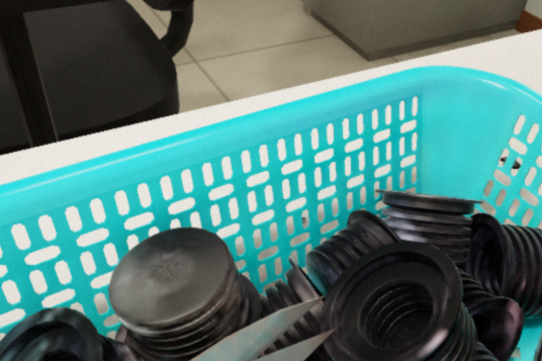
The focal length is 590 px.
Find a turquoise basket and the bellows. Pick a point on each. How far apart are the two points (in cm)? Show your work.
Turquoise basket: pixel (478, 123), depth: about 22.0 cm
Bellows: pixel (391, 341), depth: about 16.3 cm
Offset in the image plane: about 7.7 cm
Depth offset = 22.0 - 16.3 = 5.7 cm
Total distance = sqrt(offset in the image plane^2 + depth offset^2) = sqrt(7.7^2 + 5.7^2) = 9.6 cm
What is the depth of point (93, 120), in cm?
72.0
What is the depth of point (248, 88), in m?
1.719
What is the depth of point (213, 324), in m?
0.145
